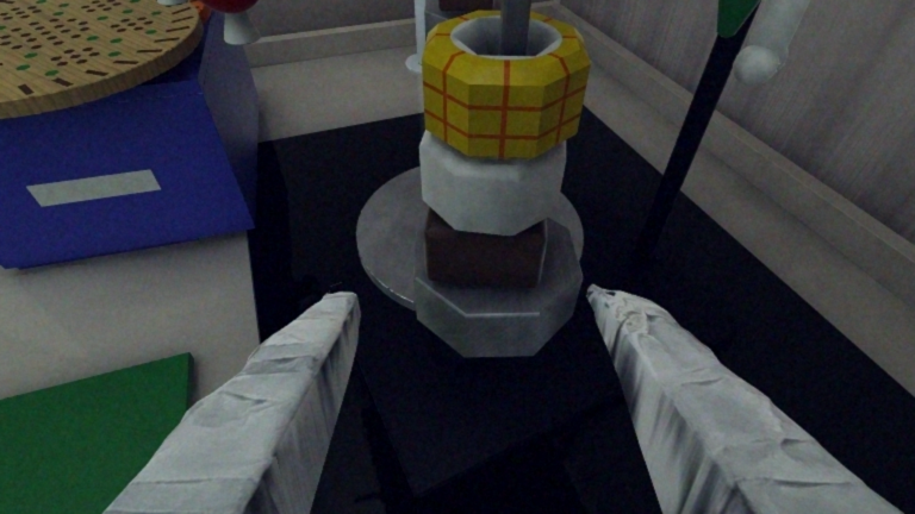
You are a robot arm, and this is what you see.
Question: Along the approach vector, what's the offset from the TCP to pixel (807, 143) (m)?
Answer: Estimated 0.315 m.

Question: Euclidean distance, fingertips → pixel (241, 281) (m)?
Answer: About 0.276 m from pixel (241, 281).

Question: Give me the side offset to pixel (807, 143), measured from the fingertips. Use m.
Answer: 0.289 m right, roughly.

Question: How far are the pincers' tips from pixel (1, 221) (m)?
Answer: Close to 0.357 m.

